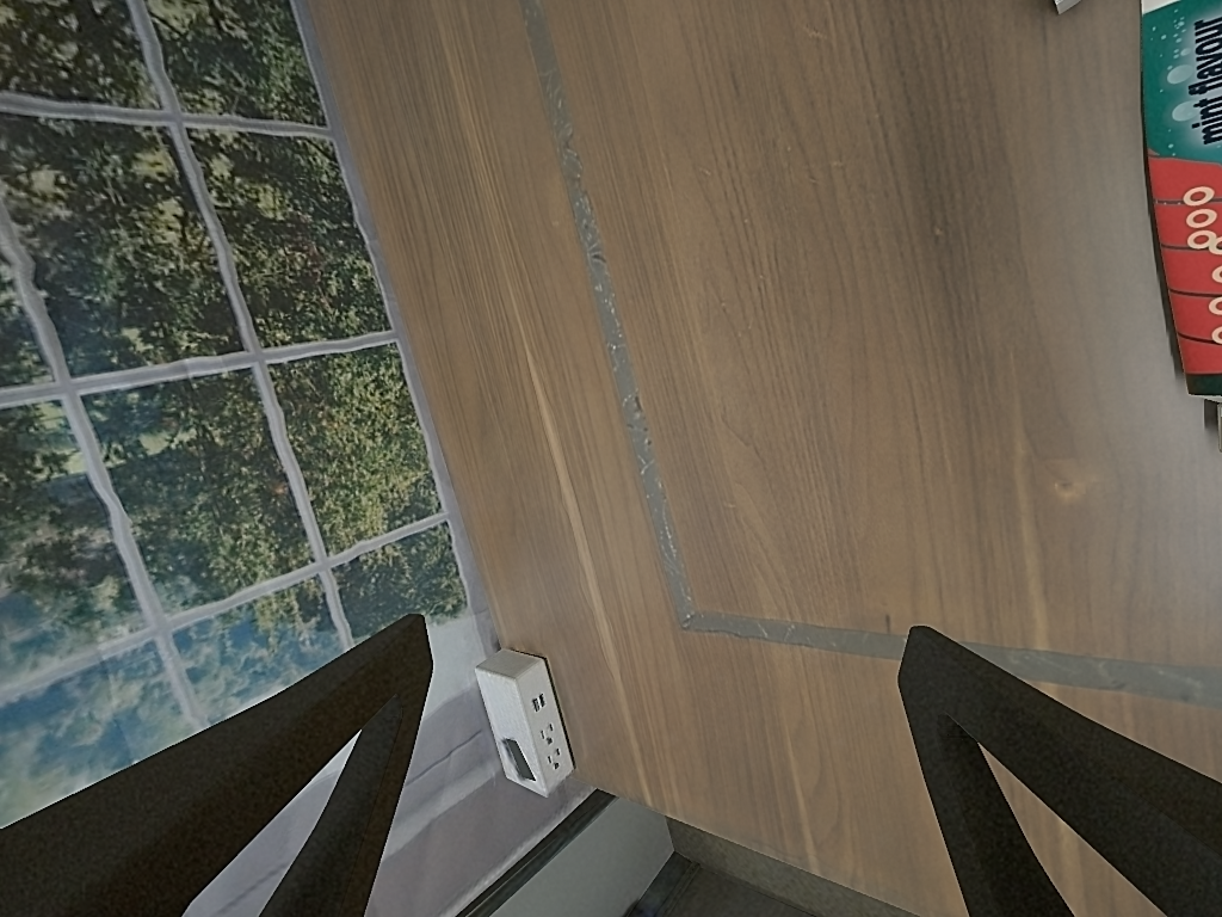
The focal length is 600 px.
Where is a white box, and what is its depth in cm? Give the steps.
Position in the image: (516, 727)
Endpoints: (506, 649), (549, 796)
Apparent size = √((549 - 506)² + (796 - 649)²) = 153 px
Real size ≈ 15.5 cm
Distance from the camera = focal length × real size / apparent size = 600 × 15.5 / 153 = 60.8 cm
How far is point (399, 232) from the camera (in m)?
0.590
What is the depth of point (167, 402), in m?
0.493
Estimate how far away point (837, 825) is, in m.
0.463
